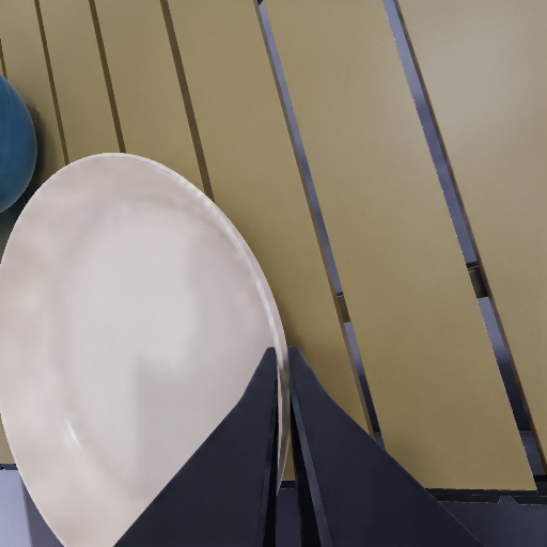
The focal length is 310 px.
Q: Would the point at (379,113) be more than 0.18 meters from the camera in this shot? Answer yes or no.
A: no
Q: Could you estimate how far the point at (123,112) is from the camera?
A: 0.201 meters
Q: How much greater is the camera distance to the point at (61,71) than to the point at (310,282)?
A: 0.078 meters
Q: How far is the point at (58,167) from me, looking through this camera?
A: 0.229 meters
